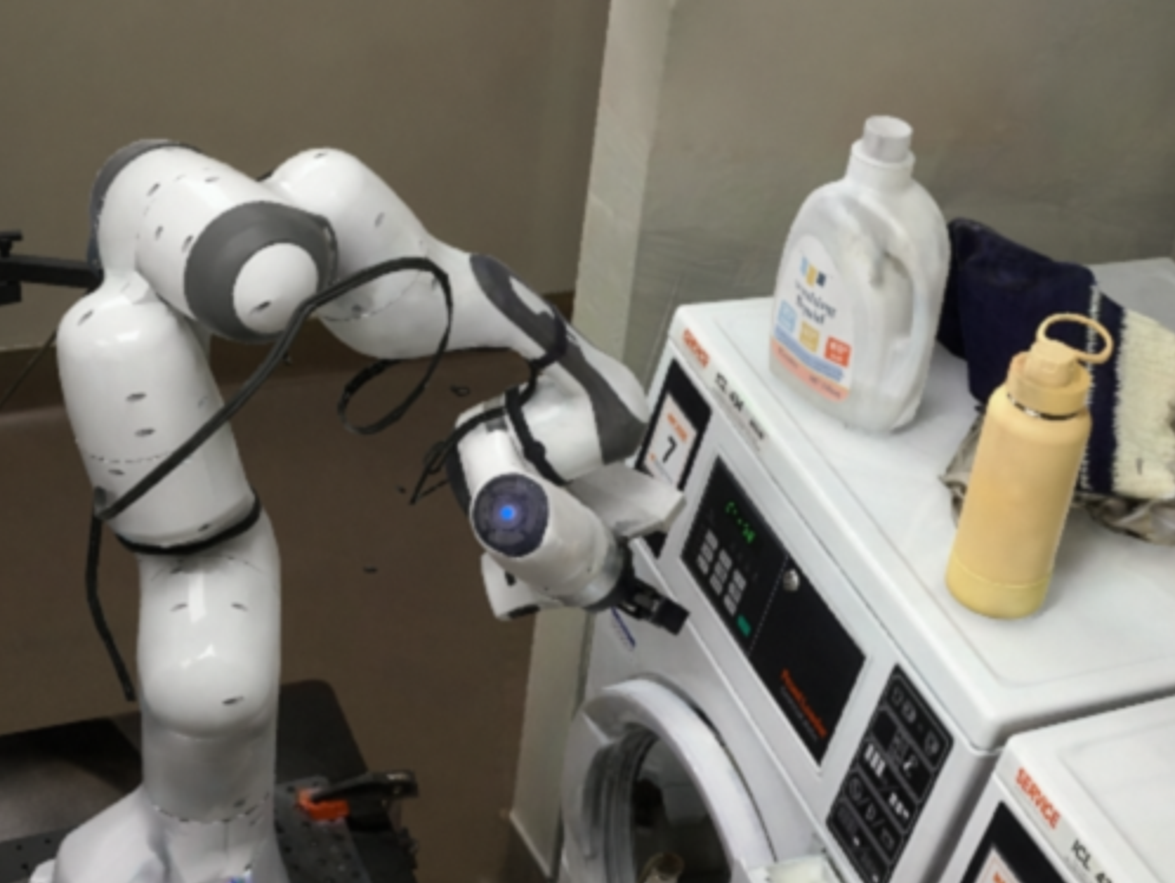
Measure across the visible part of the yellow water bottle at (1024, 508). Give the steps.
Actual size ≈ 9.0 cm
Endpoints: (965, 493), (1065, 519)
Size in pixels = sqrt((1065 - 965)^2 + (519 - 493)^2) = 103 px
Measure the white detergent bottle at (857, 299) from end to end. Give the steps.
Actual size ≈ 26.8 cm
Endpoints: (831, 417), (888, 163)
Size in pixels = sqrt((888 - 831)^2 + (417 - 163)^2) = 260 px
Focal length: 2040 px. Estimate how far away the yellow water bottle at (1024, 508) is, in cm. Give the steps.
Distance = focal length * actual size / size in pixels = 2040 * 9.0 / 103 = 178.3 cm
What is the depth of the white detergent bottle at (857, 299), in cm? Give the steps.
Distance = focal length * actual size / size in pixels = 2040 * 26.8 / 260 = 210.3 cm
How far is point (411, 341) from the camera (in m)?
1.637
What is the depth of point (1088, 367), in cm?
198.7
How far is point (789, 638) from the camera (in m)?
1.977
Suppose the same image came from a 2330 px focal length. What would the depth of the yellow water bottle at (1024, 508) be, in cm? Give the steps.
Distance = focal length * actual size / size in pixels = 2330 * 9.0 / 103 = 203.6 cm
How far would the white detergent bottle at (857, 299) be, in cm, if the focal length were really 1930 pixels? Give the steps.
Distance = focal length * actual size / size in pixels = 1930 * 26.8 / 260 = 198.9 cm
